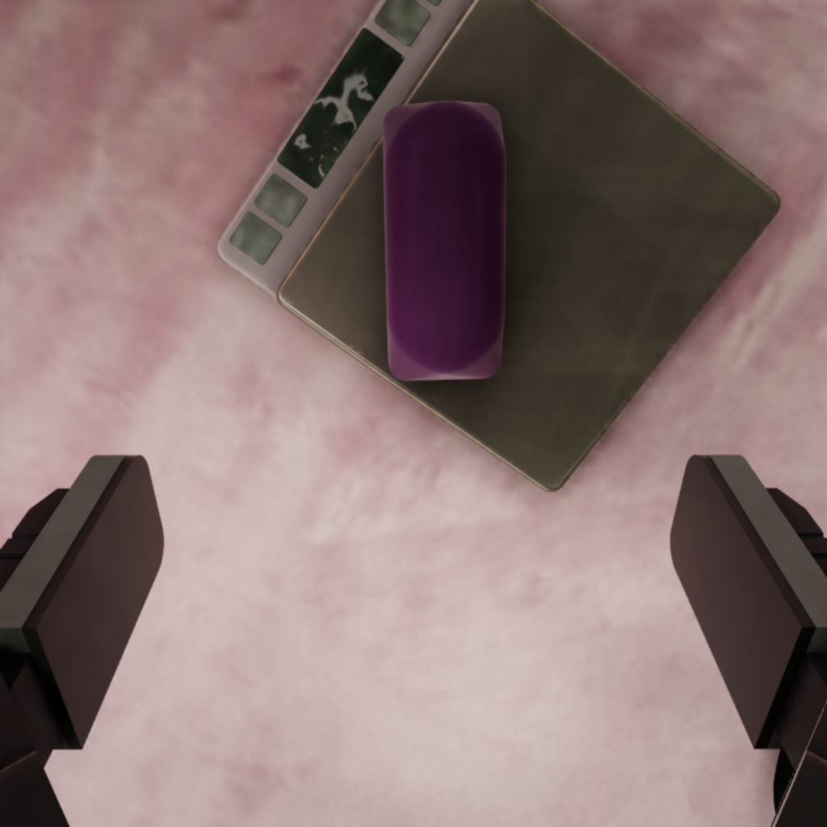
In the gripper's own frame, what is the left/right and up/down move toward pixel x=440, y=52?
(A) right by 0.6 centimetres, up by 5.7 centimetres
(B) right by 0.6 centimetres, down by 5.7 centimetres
(A)

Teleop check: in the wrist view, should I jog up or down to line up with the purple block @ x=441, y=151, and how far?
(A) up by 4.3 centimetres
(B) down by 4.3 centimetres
(A)

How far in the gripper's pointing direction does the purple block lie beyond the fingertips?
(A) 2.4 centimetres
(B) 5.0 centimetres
(B)

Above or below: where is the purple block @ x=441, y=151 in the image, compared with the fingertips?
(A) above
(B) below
(A)

